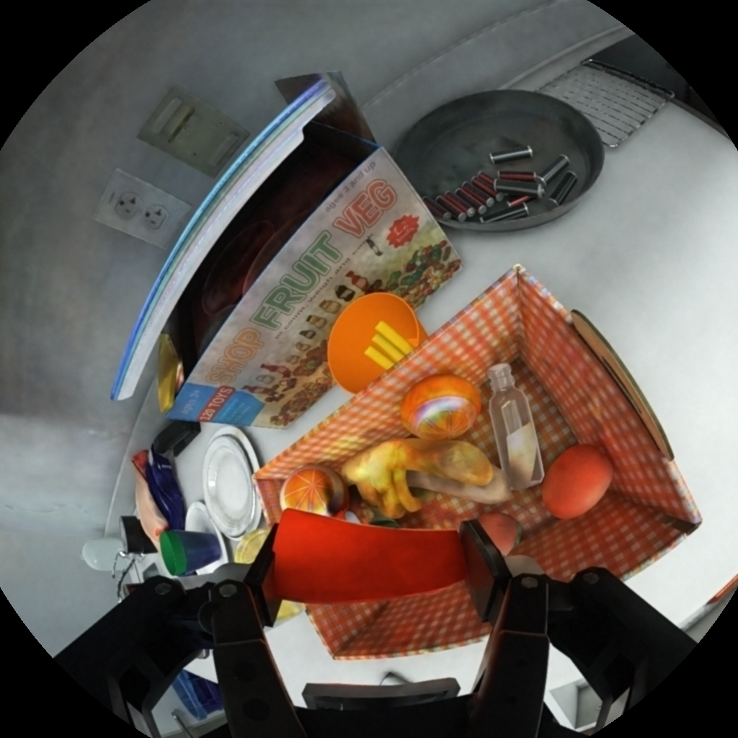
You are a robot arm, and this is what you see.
From the toy banana at column 388, row 468, how far is the toy food cardboard box at column 244, row 270? (Unit: cm) Round it.

Approx. 21 cm.

From the toy orange at column 428, row 410, how far is the spot at pixel column 537, row 97? (Unit: cm) Round it.

Approx. 40 cm.

From the spot at pixel column 378, row 450, how far is the spot at pixel column 460, row 656? (Unit: cm) Round it.

Approx. 24 cm.

From the spot at pixel column 511, row 442, how far is the spot at pixel column 189, row 228? (Unit: cm) Round it.

Approx. 24 cm.

From the spot at pixel column 310, row 102, how far is the spot at pixel column 457, row 148? (Unit: cm) Round it.

Approx. 28 cm.

In this picture, how far from the camera is the toy banana at column 388, row 468? (Unit: cm) Round it.

Approx. 21 cm.

